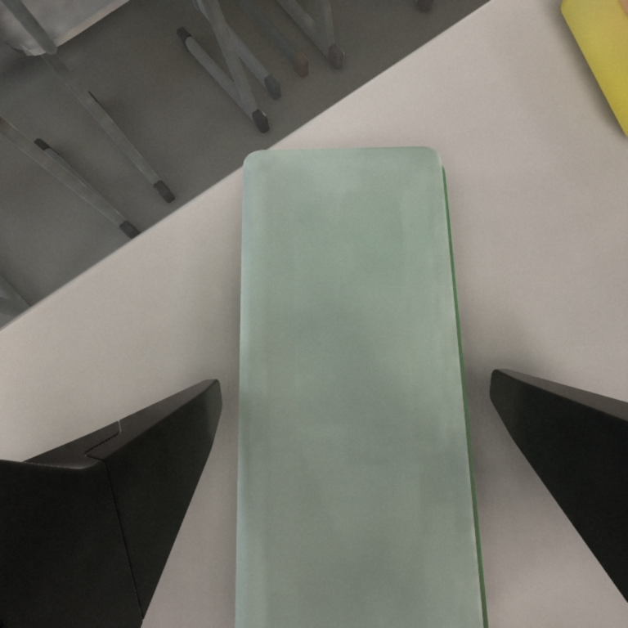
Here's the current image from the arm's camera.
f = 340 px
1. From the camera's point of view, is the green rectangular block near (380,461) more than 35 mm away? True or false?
True
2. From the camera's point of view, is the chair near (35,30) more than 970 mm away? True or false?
False
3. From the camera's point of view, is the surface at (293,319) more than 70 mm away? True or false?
True
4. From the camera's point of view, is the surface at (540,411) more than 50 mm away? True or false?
True
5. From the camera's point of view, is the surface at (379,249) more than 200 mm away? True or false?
False
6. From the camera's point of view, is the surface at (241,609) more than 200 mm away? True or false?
False
